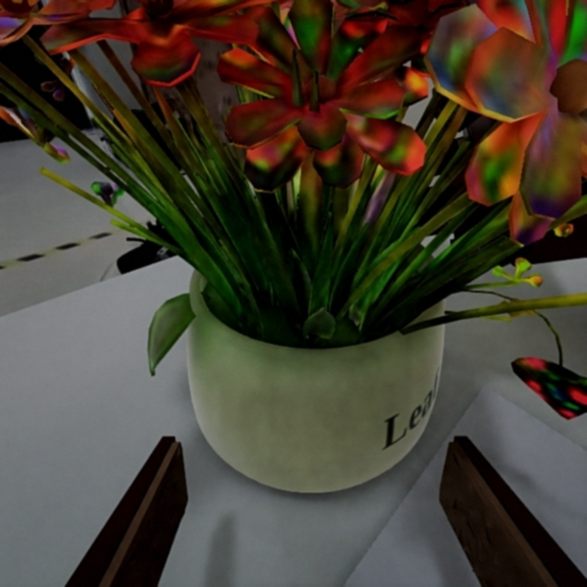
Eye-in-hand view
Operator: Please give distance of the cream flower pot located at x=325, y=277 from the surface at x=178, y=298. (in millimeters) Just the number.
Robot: 63
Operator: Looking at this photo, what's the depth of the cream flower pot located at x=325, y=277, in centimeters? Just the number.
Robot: 6.9
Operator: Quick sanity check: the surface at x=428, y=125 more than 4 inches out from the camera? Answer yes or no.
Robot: No
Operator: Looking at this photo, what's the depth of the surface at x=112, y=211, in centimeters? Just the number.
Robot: 7.7
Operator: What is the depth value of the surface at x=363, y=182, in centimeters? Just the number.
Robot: 7.8
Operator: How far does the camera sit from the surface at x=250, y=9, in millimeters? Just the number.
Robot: 54
